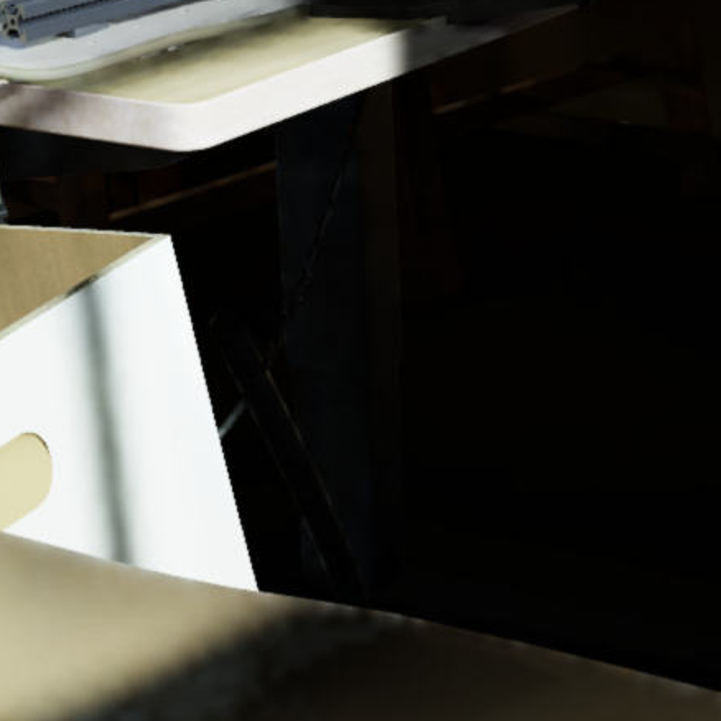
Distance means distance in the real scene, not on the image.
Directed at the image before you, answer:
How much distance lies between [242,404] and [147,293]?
0.66 meters

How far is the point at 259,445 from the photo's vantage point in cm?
369.9

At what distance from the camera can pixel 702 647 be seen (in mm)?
2876

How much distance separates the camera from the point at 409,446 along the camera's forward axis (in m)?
3.68

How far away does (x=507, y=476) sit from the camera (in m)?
3.59

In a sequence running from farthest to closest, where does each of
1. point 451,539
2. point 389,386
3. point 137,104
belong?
point 451,539, point 389,386, point 137,104

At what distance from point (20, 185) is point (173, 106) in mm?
1825

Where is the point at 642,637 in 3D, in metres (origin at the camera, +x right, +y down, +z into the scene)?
(0.210, 0.207, 2.899)

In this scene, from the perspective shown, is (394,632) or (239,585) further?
(239,585)

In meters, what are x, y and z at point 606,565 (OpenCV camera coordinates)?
(0.213, 0.177, 3.364)

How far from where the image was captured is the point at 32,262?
1.75m

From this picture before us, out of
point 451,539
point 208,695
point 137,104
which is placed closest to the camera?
point 208,695

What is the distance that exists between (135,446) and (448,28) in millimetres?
540

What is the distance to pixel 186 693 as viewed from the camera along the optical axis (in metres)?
0.98

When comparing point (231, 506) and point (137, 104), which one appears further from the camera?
point (137, 104)

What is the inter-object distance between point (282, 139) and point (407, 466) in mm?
752

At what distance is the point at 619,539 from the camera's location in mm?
3426

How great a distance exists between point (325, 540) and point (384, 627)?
1.67m

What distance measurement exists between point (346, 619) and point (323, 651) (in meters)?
0.02

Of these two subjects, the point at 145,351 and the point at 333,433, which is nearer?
the point at 145,351

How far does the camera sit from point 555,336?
3.97m

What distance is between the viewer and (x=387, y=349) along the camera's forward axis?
2964 mm

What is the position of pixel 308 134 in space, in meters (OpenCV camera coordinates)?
(-0.039, -0.169, 2.913)
